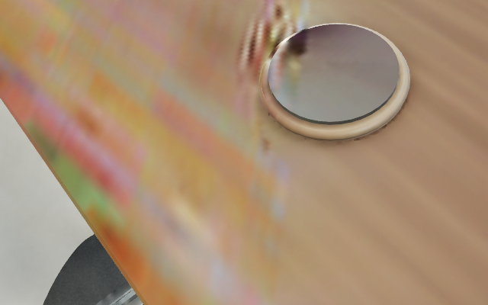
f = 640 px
The round disc is roughly 0.047 m across.
